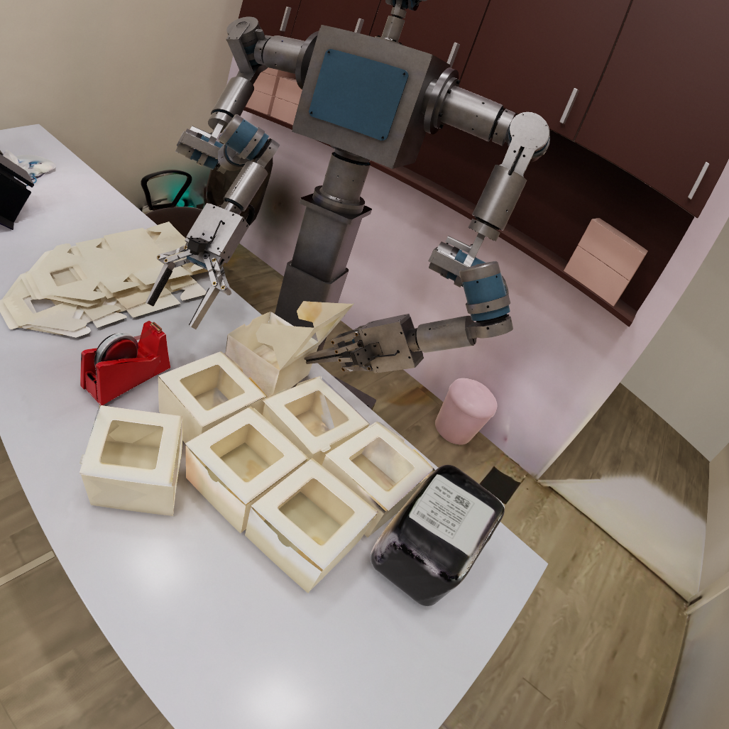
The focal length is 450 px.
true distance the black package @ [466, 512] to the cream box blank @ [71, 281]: 96 centimetres.
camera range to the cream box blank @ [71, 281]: 89 centimetres.
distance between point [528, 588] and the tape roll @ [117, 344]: 82 centimetres.
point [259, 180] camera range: 76 centimetres.
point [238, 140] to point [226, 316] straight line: 42 centimetres.
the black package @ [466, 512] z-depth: 63 centimetres.
